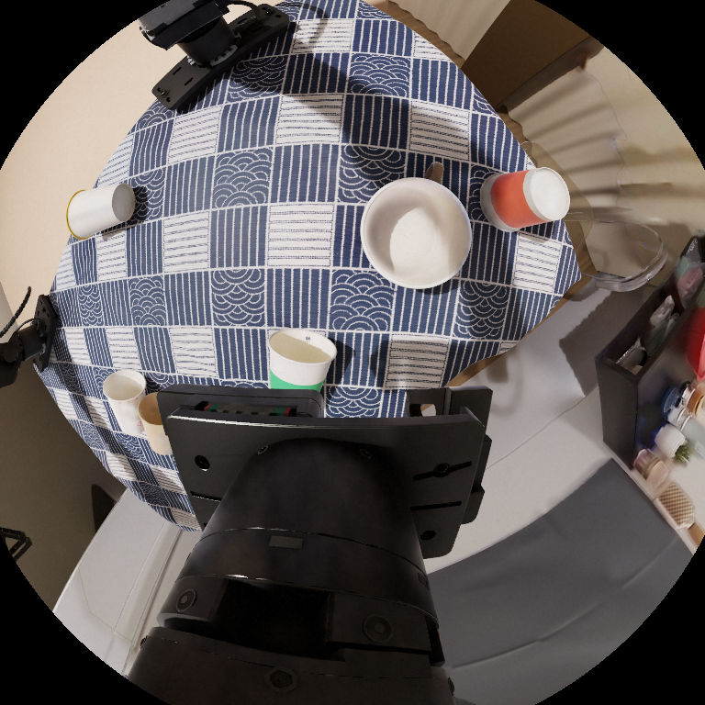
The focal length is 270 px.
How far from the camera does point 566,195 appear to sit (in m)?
0.182

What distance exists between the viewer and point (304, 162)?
255 millimetres

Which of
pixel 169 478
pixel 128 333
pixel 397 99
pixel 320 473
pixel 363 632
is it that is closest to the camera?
pixel 363 632

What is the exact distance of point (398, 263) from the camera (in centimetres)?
29.5

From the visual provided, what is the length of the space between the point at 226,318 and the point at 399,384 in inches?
9.55

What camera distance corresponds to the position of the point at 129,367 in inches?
13.80

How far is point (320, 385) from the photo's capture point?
30.5 cm

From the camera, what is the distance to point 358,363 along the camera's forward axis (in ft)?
1.136

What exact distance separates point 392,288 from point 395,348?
0.246ft

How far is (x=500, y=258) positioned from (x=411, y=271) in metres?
0.122

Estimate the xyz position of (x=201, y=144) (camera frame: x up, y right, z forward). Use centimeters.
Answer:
(26.1, -19.0, 23.6)

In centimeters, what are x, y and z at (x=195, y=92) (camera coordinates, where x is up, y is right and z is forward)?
(33.7, -20.3, 19.5)

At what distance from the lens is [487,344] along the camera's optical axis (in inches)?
13.03

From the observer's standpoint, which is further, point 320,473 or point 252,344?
point 252,344

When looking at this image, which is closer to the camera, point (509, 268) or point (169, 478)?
point (509, 268)

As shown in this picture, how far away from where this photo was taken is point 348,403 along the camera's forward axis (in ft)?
1.196

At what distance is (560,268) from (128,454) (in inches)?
34.17
